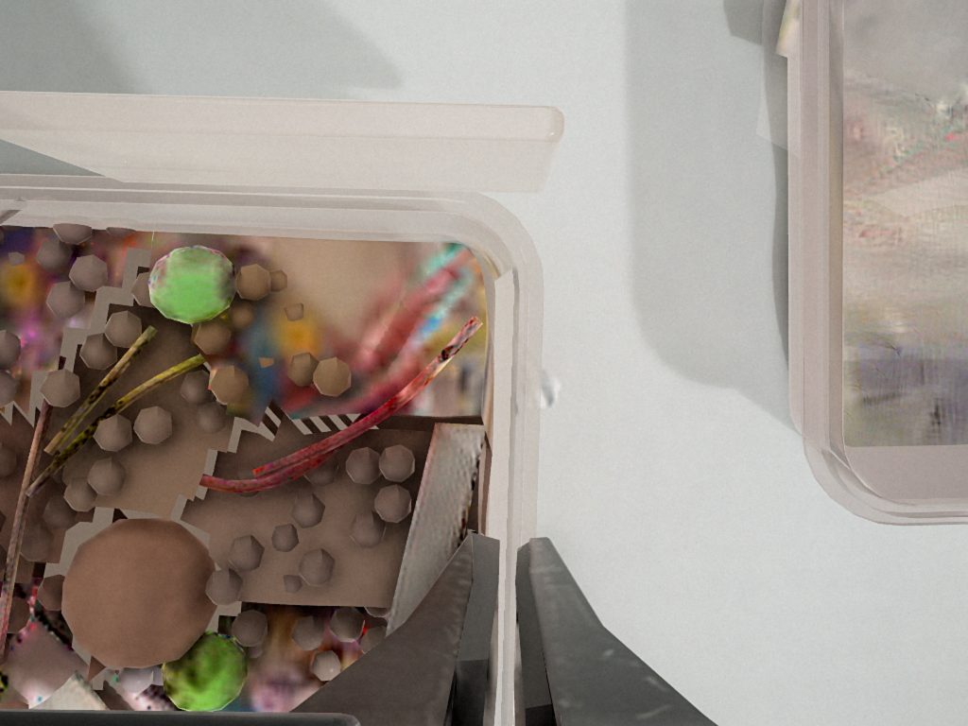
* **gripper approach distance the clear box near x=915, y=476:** 15 mm
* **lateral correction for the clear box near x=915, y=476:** Right
